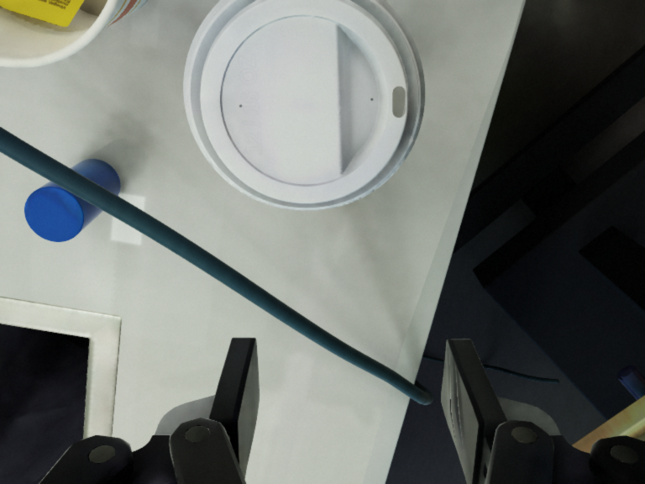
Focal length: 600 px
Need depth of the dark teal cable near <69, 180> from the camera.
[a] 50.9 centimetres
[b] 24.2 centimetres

[b] 24.2 centimetres

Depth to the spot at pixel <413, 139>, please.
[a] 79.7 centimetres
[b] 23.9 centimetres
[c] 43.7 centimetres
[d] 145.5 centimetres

[b] 23.9 centimetres

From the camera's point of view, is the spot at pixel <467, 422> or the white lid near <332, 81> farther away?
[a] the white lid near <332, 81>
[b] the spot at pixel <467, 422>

[a] the white lid near <332, 81>

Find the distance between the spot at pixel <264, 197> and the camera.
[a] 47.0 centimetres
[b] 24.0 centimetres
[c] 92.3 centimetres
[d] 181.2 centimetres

[b] 24.0 centimetres

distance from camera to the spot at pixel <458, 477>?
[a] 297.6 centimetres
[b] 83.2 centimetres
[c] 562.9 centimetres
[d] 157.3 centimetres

[d] 157.3 centimetres

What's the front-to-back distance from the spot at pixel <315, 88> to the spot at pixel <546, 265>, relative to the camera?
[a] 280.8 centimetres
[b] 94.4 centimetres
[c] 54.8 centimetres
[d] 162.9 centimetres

[b] 94.4 centimetres

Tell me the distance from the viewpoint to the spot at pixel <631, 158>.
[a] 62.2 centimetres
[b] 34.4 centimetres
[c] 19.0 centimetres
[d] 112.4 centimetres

[d] 112.4 centimetres

